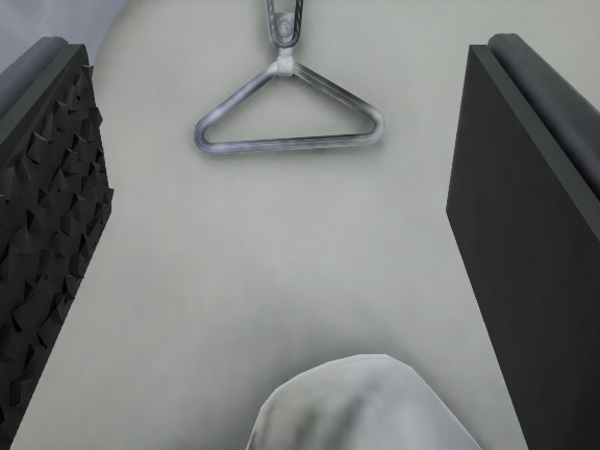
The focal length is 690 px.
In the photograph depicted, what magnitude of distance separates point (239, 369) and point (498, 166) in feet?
0.412

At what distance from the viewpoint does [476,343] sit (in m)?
0.187

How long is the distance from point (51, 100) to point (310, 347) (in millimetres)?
124

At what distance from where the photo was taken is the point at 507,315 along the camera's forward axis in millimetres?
70

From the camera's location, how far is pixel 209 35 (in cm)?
17.3

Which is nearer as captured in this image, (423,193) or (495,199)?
(495,199)

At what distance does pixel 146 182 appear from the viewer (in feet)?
0.579

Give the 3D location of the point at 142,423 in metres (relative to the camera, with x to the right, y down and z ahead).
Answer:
(-0.043, 0.054, 0.185)

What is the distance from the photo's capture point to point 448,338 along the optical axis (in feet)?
0.610

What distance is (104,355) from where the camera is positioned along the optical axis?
0.596 feet

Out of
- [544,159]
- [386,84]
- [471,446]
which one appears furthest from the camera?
[386,84]

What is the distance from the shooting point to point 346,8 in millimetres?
173

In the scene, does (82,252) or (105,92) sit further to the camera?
(105,92)

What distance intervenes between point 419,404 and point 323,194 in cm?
6.0

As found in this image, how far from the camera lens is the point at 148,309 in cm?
18.1

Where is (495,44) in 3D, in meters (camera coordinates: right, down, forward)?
(0.023, -0.022, 0.084)

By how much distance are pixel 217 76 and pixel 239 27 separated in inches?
0.53
